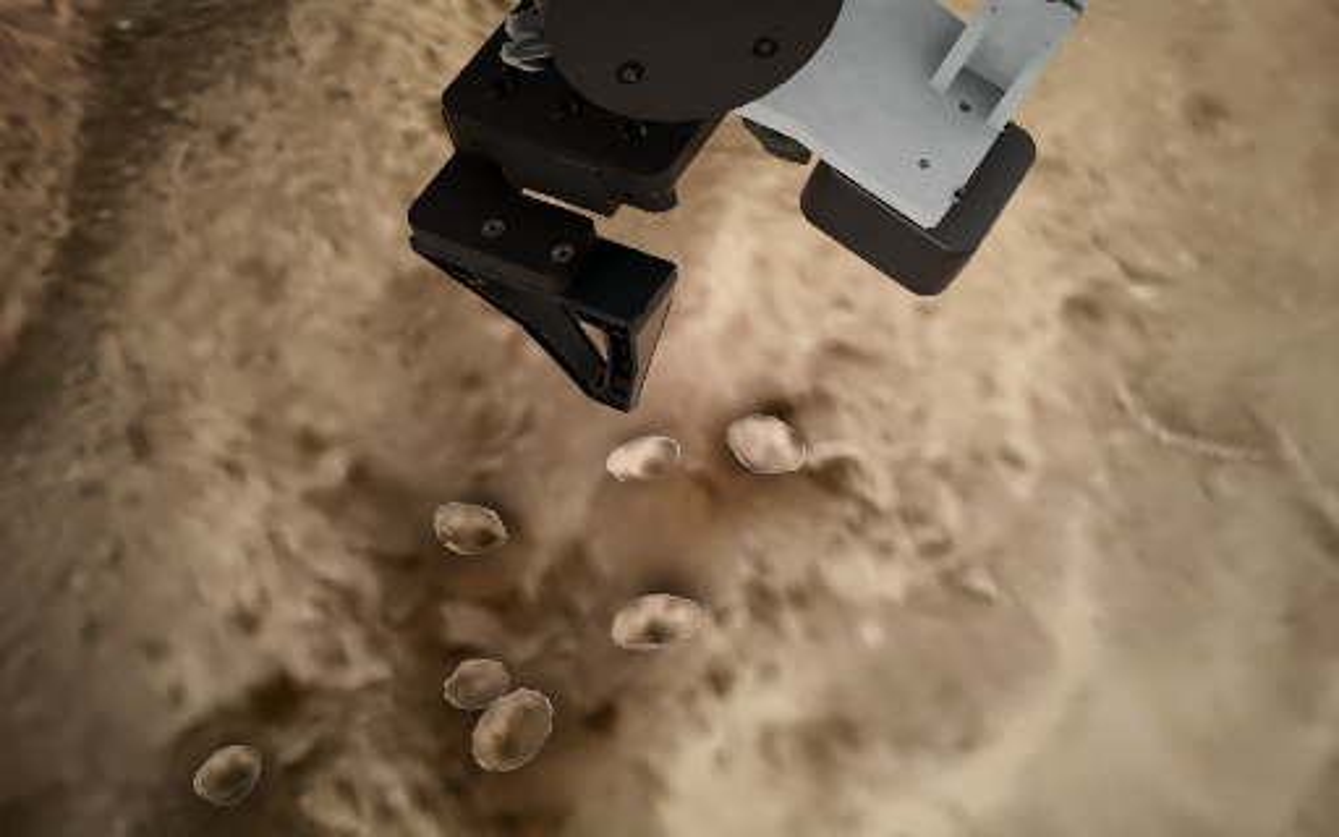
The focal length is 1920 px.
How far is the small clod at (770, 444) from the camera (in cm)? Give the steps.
Real span ≈ 2.3 cm
Opposite edges: (730, 444), (802, 444)
Span in the image = 802 - 730 = 72 px
Depth = focal length × real span / span in the image = 1920 × 2.3 / 72 = 61.3 cm
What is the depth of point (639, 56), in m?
0.35
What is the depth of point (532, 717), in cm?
56.6
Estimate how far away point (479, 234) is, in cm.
46.3
